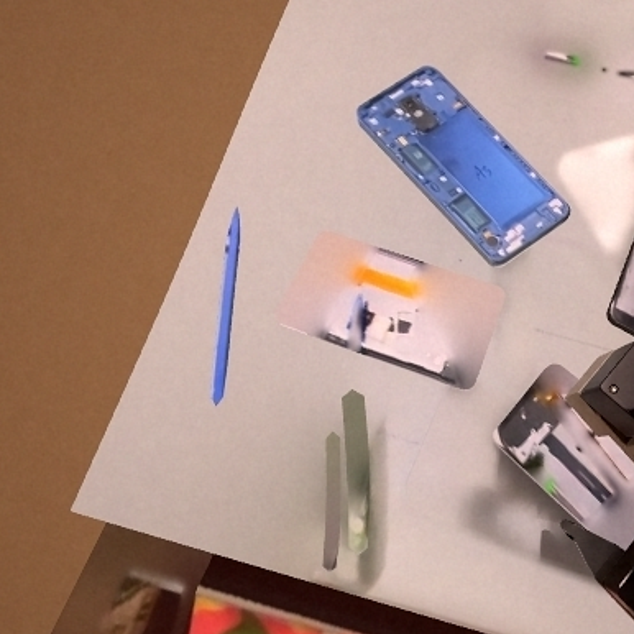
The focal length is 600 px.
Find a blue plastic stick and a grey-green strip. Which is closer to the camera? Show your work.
Blue plastic stick: pixel (227, 294), depth ~ 44.2 cm
Grey-green strip: pixel (353, 450), depth ~ 39.3 cm
Depths: 39.3 < 44.2
Closer to the camera: grey-green strip
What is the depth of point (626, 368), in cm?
24.9
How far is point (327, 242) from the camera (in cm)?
45.0
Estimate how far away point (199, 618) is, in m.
0.553
